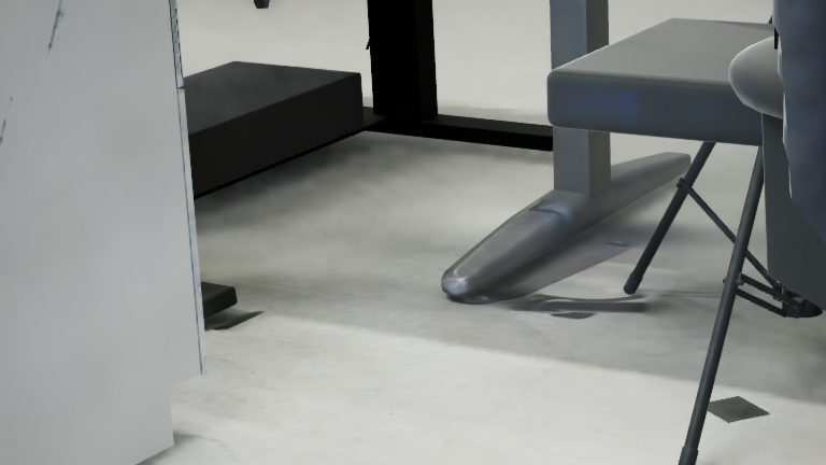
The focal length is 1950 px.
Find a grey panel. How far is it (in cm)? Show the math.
Location: (196, 294)
Edges: (180, 88), (204, 373)
Apparent span = √((204 - 180)² + (373 - 88)²) = 286 px
Actual span ≈ 29.9 cm
Distance = focal length · actual span / apparent span = 1950 · 29.9 / 286 = 203.9 cm
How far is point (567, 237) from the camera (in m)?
2.586
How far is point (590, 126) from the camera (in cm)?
127.6
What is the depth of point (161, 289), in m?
1.945
